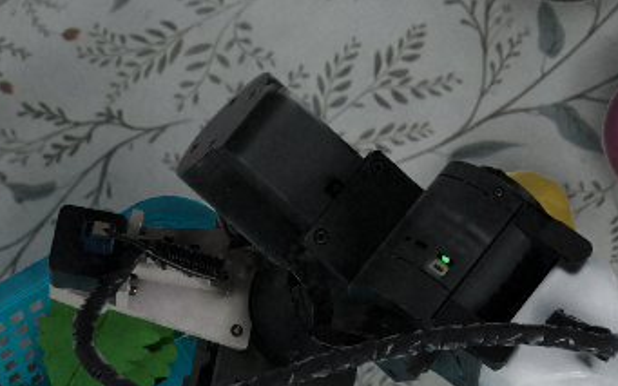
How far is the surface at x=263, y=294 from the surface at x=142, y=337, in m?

0.21 metres

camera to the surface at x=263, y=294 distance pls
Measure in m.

1.59 metres

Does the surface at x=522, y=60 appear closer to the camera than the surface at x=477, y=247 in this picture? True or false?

False

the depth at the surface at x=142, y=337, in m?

1.79 metres

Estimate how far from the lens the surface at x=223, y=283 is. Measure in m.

1.60 metres

